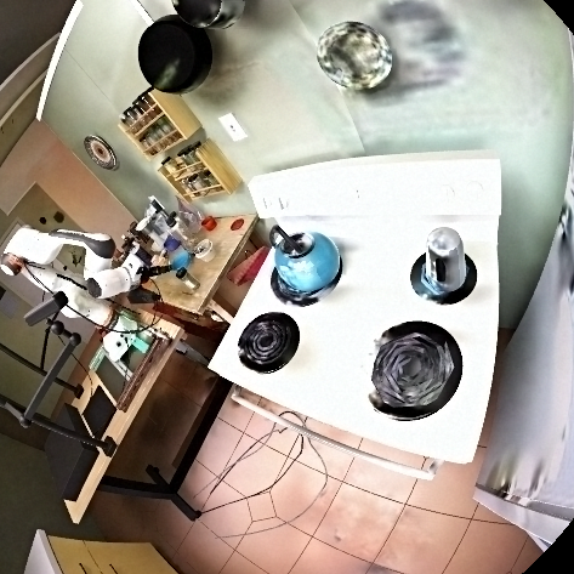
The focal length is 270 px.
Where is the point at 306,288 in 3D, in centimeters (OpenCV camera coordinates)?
(5.6, 0.4, 78.4)

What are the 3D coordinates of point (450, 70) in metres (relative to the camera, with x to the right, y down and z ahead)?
(0.424, -0.518, 0.439)

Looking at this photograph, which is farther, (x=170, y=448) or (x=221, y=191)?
(x=170, y=448)

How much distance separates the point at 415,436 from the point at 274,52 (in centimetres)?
99.8

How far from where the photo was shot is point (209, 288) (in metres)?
1.059

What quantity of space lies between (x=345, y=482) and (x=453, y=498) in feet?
1.865

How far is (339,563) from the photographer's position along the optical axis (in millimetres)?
853

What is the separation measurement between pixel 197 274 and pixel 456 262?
100.0cm

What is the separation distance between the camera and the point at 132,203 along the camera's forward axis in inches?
64.45

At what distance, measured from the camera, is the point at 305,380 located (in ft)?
2.179

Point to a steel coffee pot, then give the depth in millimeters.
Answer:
[442, 256], 529 millimeters

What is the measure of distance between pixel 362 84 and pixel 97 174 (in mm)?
1777

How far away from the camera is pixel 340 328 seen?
2.339 feet

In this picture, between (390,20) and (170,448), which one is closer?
(390,20)

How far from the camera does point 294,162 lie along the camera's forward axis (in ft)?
2.974

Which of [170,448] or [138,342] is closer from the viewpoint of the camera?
[138,342]

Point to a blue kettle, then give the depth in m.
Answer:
[308,260], 0.747 m

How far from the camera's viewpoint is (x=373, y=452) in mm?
1189

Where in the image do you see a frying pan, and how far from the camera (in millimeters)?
(176,44), 483 millimeters

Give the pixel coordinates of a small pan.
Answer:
(203, 0)

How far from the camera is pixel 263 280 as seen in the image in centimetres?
93.4
